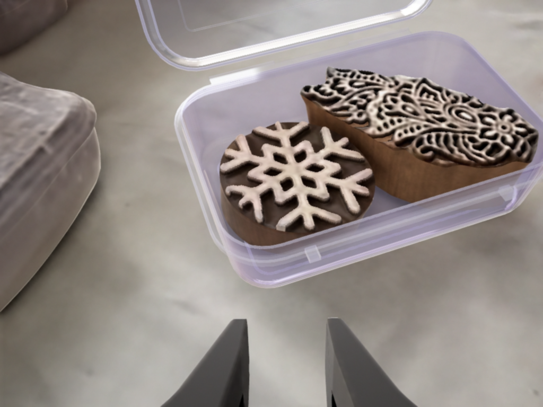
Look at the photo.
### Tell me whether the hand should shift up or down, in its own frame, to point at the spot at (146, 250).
Move down.

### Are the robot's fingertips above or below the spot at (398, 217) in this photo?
In the photo, the robot's fingertips are below the spot at (398, 217).

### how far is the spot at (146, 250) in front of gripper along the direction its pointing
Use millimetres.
The spot at (146, 250) is 104 mm ahead.

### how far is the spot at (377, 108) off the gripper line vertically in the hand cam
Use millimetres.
The spot at (377, 108) is 4 mm up.

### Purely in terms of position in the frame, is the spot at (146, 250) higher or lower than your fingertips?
The spot at (146, 250) is higher in the frame.

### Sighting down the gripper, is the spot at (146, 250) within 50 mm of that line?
No

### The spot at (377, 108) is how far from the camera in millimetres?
It's roughly 231 mm from the lens.

